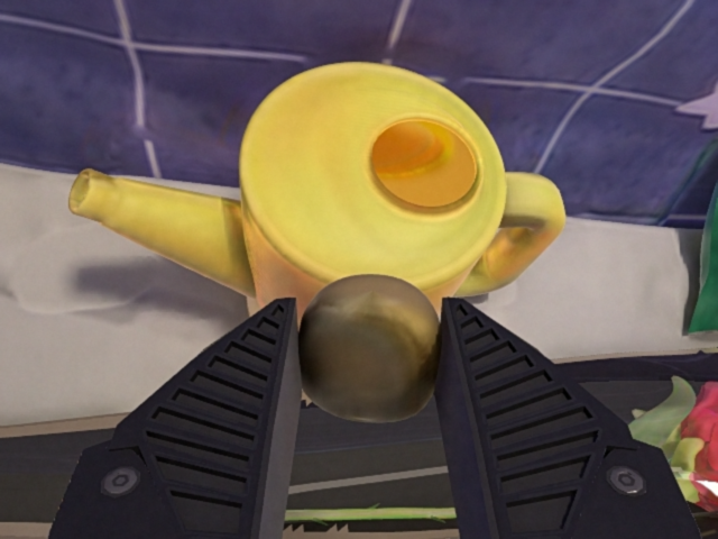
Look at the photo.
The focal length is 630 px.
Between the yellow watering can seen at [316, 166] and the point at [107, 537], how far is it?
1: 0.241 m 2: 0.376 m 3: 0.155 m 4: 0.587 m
3
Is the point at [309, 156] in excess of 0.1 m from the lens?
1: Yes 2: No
1
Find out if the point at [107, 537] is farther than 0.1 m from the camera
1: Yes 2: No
2
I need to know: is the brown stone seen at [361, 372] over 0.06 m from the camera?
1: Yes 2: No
1
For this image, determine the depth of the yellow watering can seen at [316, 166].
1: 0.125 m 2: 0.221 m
2
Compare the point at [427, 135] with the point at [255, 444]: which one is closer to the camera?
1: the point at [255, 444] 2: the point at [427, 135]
1
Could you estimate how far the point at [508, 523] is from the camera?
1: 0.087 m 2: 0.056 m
1
